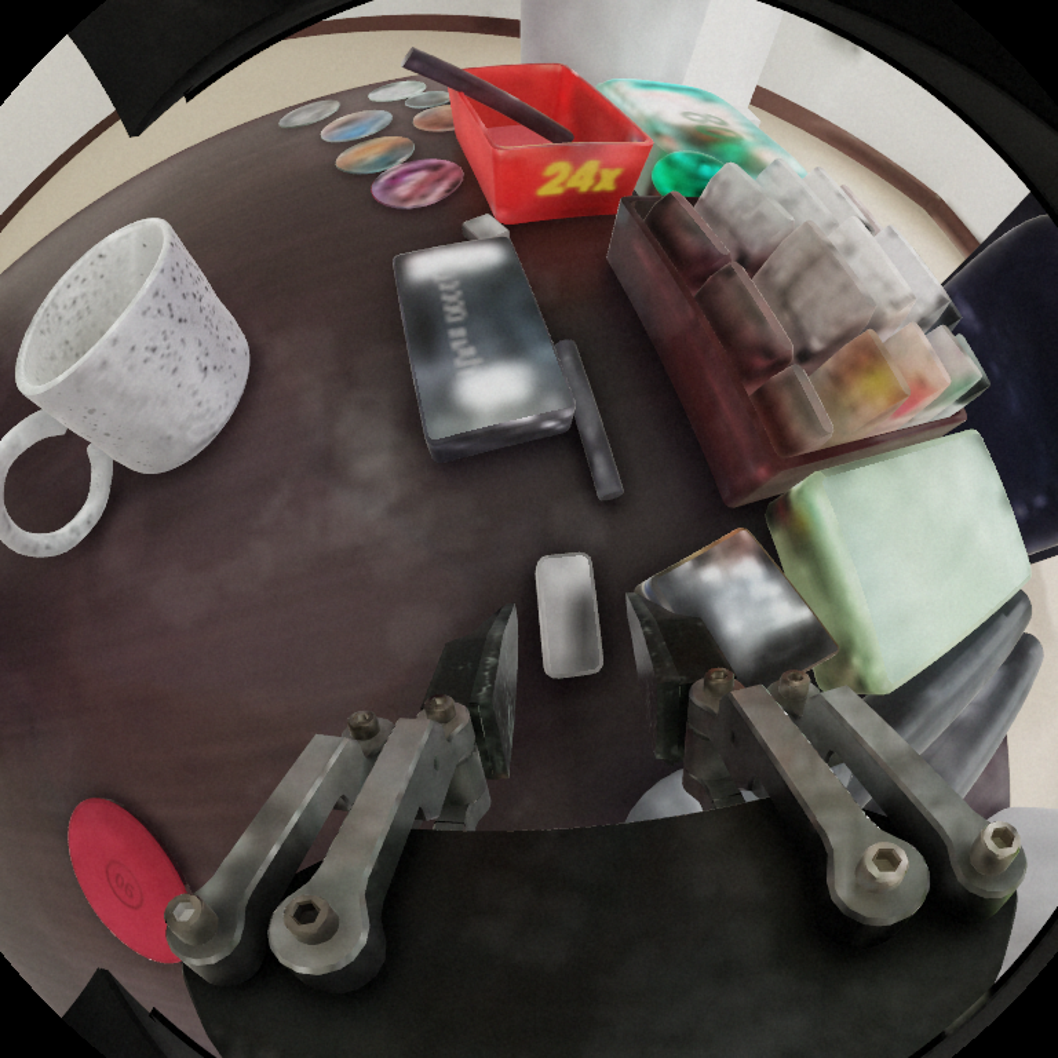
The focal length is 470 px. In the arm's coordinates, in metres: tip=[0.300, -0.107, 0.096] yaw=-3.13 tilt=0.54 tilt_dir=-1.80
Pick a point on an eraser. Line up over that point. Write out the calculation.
Eraser: at (562, 623)
Going straight down, the gripper lands at: (565, 612)
Offset right in the picture ~ -0.001 m
Offset up in the picture ~ -0.004 m
Picture right, in the arm's axes = (cos(yaw), sin(yaw)) = (cos(-3.13), sin(-3.13)) = (-1.000, -0.012)
Picture up, in the arm's axes = (-sin(yaw), cos(yaw)) = (0.012, -1.000)
Move = offset right * picture right + offset up * picture up = -0.001 * (-1.000, -0.012) + (-0.004) * (0.012, -1.000) = (0.001, 0.004) m
Target = tip + move = (0.300, -0.107) + (0.001, 0.004) = (0.301, -0.103) m
Distance to move = sqrt(0.001**2 + 0.004**2) = 0.004 m
Lined up already (within 0.02 m)? 0.004 < 0.02, so yes
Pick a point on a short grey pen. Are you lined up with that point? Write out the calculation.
Short grey pen: at (594, 449)
Going straight down, the gripper lands at: (565, 612)
Offset right in the picture ~ 0.018 m
Offset up in the picture ~ 0.060 m
Picture right, in the arm's axes = (cos(yaw), sin(yaw)) = (cos(-3.13), sin(-3.13)) = (-1.000, -0.012)
Picture up, in the arm's axes = (-sin(yaw), cos(yaw)) = (0.012, -1.000)
Move = offset right * picture right + offset up * picture up = 0.018 * (-1.000, -0.012) + 0.060 * (0.012, -1.000) = (-0.017, -0.060) m
Target = tip + move = (0.300, -0.107) + (-0.017, -0.060) = (0.283, -0.167) m
Distance to move = sqrt((-0.017)**2 + (-0.060)**2) = 0.062 m
Lined up (within 0.02 m)? 0.062 >= 0.02, so no
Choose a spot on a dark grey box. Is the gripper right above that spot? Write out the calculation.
Dark grey box: at (510, 356)
Going straight down, the gripper lands at: (565, 612)
Offset right in the picture ~ -0.011 m
Offset up in the picture ~ 0.097 m
Picture right, in the arm's axes = (cos(yaw), sin(yaw)) = (cos(-3.13), sin(-3.13)) = (-1.000, -0.012)
Picture up, in the arm's axes = (-sin(yaw), cos(yaw)) = (0.012, -1.000)
Move = offset right * picture right + offset up * picture up = -0.011 * (-1.000, -0.012) + 0.097 * (0.012, -1.000) = (0.012, -0.097) m
Target = tip + move = (0.300, -0.107) + (0.012, -0.097) = (0.312, -0.204) m
Distance to move = sqrt(0.012**2 + (-0.097)**2) = 0.098 m
Lined up (within 0.02 m)? 0.098 >= 0.02, so no
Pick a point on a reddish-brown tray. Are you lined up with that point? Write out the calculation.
Reddish-brown tray: at (692, 338)
Going straight down, the gripper lands at: (565, 612)
Offset right in the picture ~ 0.060 m
Offset up in the picture ~ 0.097 m
Picture right, in the arm's axes = (cos(yaw), sin(yaw)) = (cos(-3.13), sin(-3.13)) = (-1.000, -0.012)
Picture up, in the arm's axes = (-sin(yaw), cos(yaw)) = (0.012, -1.000)
Move = offset right * picture right + offset up * picture up = 0.060 * (-1.000, -0.012) + 0.097 * (0.012, -1.000) = (-0.059, -0.098) m
Target = tip + move = (0.300, -0.107) + (-0.059, -0.098) = (0.241, -0.205) m
Distance to move = sqrt((-0.059)**2 + (-0.098)**2) = 0.114 m
Lined up (within 0.02 m)? 0.114 >= 0.02, so no
